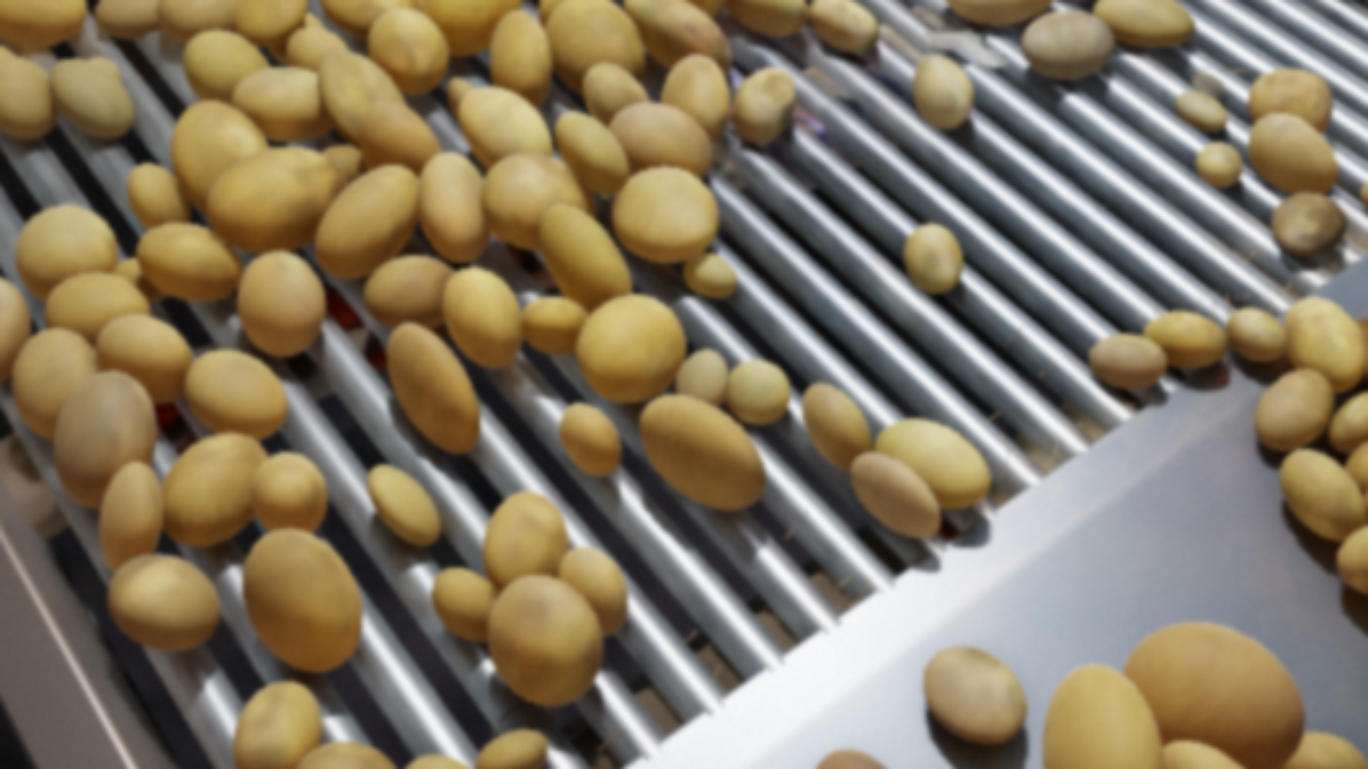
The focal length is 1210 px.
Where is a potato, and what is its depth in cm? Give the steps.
Location: (690, 460)
Edges: (642, 413), (762, 492)
Size in the image = √((762 − 642)² + (492 − 413)²) = 144 px
True size ≈ 6.2 cm
Depth = focal length × true size ÷ size in the image = 1210 × 6.2 ÷ 144 = 52.1 cm
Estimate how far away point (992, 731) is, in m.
0.475
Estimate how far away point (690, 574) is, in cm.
52.6
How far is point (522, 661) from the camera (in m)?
0.465
